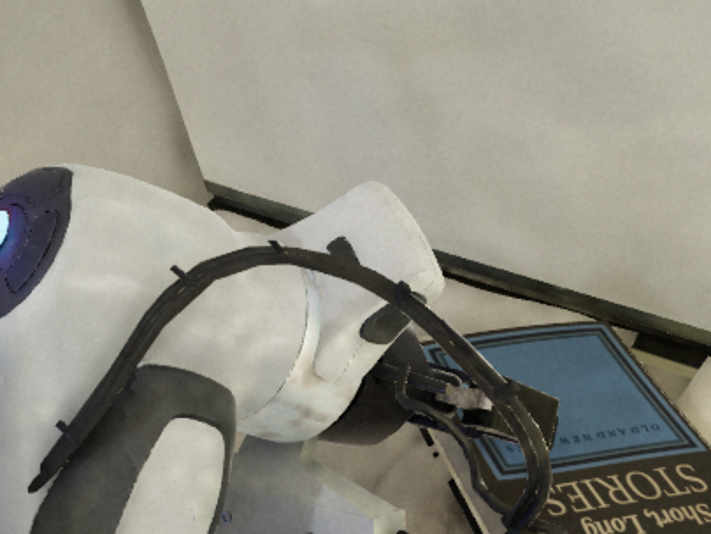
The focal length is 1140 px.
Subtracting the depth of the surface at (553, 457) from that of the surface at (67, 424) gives -25 centimeters.
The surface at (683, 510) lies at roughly 64 centimeters from the camera.
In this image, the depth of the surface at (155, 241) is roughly 43 centimeters.
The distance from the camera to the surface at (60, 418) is 42 centimeters.
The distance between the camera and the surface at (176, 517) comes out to 44 centimeters.
